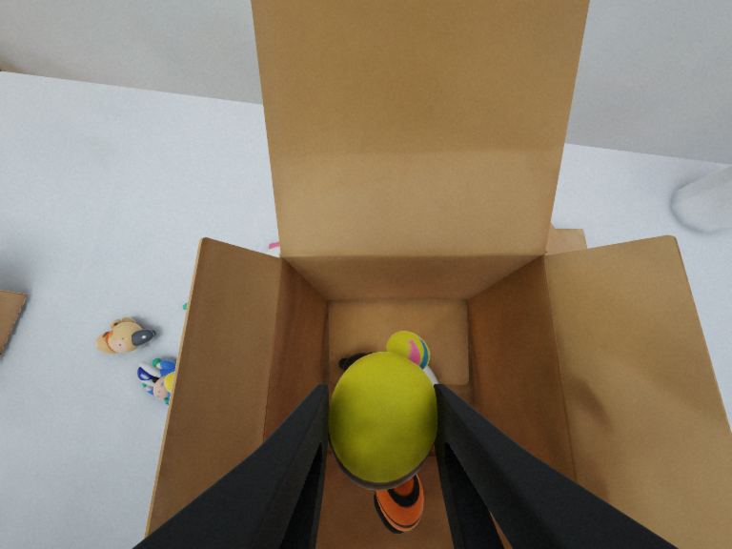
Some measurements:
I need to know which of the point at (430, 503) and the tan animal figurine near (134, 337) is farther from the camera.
tan animal figurine near (134, 337)

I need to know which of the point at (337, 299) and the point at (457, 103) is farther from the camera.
point at (337, 299)

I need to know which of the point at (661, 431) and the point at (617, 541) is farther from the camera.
point at (661, 431)

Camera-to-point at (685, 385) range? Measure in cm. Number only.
10.5

